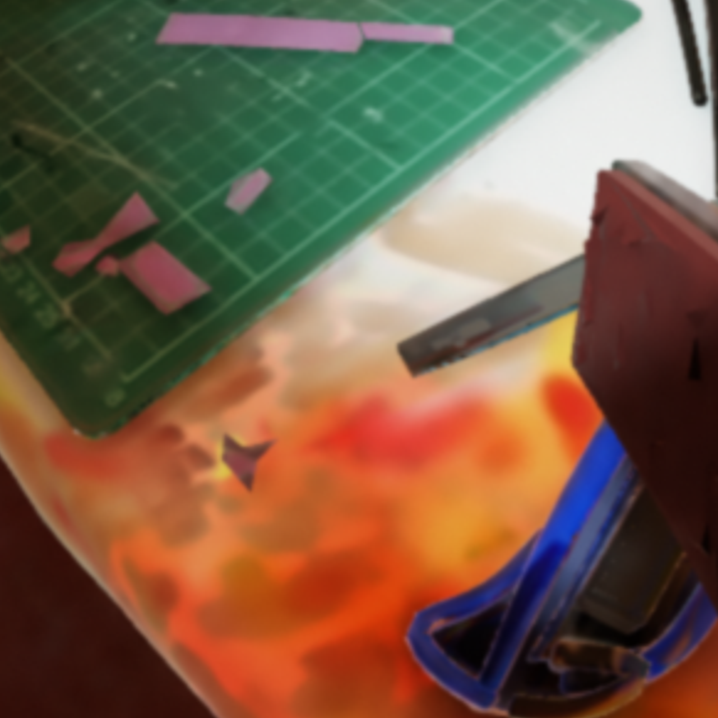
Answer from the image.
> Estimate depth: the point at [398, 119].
21.6 cm
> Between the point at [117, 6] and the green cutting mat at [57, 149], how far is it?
7.1 cm
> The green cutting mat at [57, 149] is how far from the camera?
21.7 cm
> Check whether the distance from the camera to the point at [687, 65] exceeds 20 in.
No
